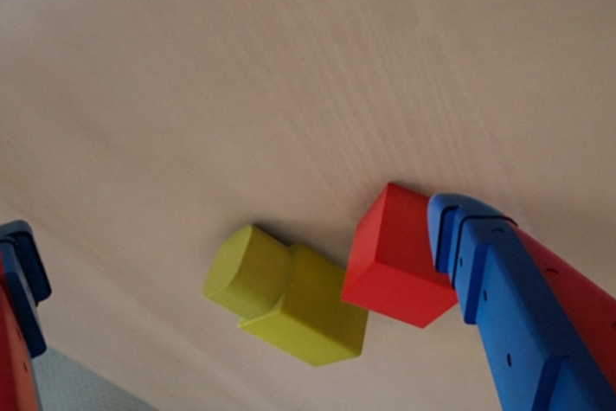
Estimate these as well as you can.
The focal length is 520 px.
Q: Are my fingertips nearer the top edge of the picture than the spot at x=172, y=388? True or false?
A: True.
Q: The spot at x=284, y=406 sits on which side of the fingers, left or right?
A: Left.
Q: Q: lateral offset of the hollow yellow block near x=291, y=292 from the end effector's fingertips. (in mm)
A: 18 millimetres left.
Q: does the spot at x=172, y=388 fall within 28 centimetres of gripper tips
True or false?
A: False.
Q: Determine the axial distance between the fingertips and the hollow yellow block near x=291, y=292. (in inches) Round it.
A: Roughly 3 inches.
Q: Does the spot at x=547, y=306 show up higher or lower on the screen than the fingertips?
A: Lower.
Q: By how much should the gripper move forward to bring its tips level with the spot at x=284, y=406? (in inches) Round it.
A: Roughly 7 inches.
